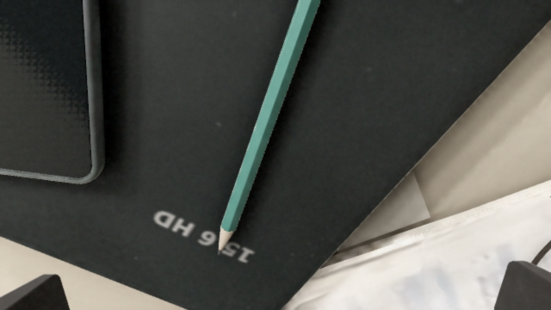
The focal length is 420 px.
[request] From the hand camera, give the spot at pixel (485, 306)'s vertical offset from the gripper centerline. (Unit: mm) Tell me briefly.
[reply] That's 129 mm down, gripper frame.
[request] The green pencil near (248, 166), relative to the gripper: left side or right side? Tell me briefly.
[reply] Should be left.
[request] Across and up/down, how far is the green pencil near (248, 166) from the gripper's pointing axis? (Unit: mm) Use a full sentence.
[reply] It's 12 mm to the left and 19 mm down in the gripper's frame.
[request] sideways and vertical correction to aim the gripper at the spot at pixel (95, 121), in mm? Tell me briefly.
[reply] Shift 68 mm to the left and 3 mm up.
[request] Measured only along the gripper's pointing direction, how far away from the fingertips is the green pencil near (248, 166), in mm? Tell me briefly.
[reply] About 87 mm.
